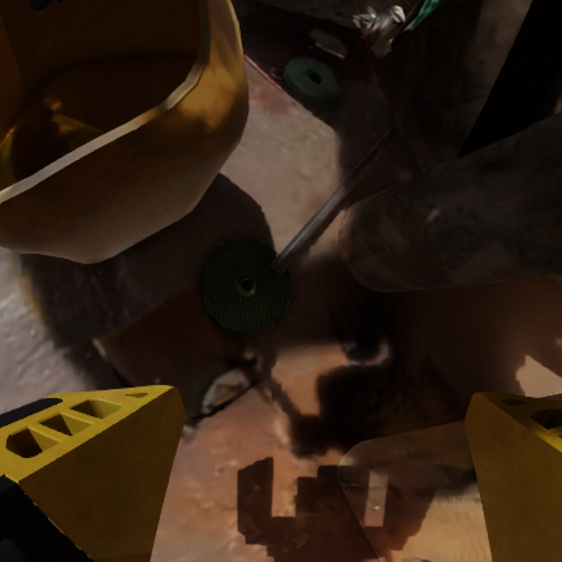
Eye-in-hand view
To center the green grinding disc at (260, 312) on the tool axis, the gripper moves 5 centimetres left and 5 centimetres down.
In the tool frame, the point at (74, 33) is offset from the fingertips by 15 centimetres left, 15 centimetres up and 9 centimetres forward.
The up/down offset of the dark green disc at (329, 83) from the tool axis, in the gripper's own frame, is 14 centimetres up.
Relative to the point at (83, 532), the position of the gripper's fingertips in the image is higher.
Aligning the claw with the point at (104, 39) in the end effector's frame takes 13 centimetres left and 15 centimetres up.
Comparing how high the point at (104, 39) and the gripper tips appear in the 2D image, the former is higher.
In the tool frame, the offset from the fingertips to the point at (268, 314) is 5 centimetres left, 5 centimetres down and 16 centimetres forward.
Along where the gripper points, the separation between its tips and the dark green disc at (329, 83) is 32 centimetres.
